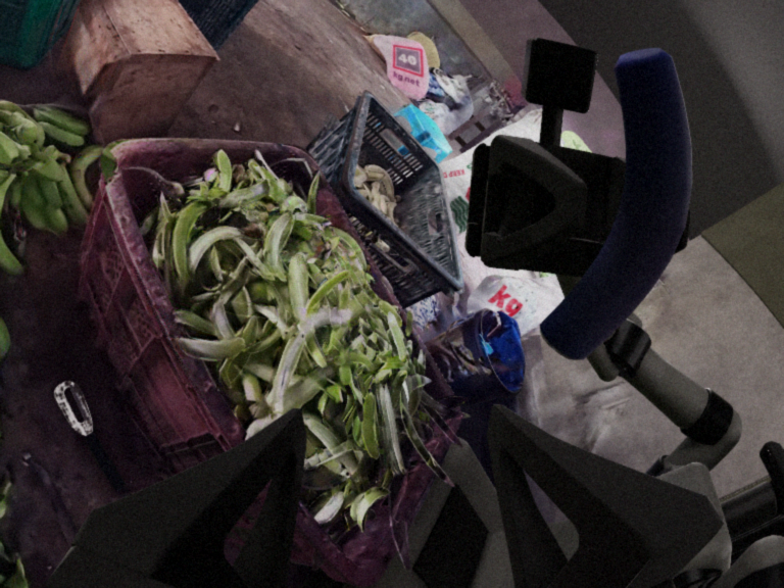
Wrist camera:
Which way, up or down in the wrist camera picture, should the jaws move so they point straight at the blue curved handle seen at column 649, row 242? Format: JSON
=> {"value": "up"}
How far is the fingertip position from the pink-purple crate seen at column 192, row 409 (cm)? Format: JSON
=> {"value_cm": 28.5}
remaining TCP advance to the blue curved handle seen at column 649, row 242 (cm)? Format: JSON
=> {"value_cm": 0.8}
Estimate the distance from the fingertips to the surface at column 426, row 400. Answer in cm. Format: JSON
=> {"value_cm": 39.5}
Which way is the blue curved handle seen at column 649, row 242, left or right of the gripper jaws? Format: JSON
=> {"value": "right"}
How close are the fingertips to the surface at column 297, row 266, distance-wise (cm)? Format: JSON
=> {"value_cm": 26.2}
